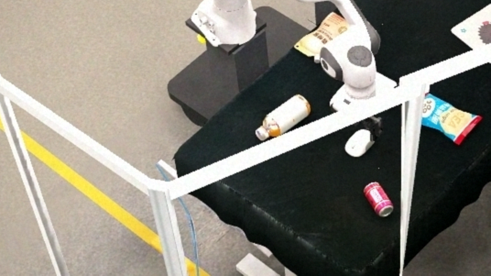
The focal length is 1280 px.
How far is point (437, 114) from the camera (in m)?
3.786
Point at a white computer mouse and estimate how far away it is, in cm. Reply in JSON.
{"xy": [361, 144], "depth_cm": 374.8}
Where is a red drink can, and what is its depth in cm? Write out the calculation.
Position in the image: (376, 193)
Endpoints: (368, 184), (388, 214)
Span in pixels = sqrt((388 - 368)^2 + (214 - 184)^2) = 36 px
True span: about 10.1 cm
Depth = focal length * true span / span in pixels = 1280 * 10.1 / 36 = 359.1 cm
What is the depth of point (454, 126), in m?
3.759
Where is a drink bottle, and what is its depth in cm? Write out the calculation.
Position in the image: (275, 122)
Endpoints: (266, 130), (307, 101)
Span in pixels = sqrt((307 - 266)^2 + (130 - 101)^2) = 50 px
True span: about 15.5 cm
Depth = focal length * true span / span in pixels = 1280 * 15.5 / 50 = 396.8 cm
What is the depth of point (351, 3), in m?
3.565
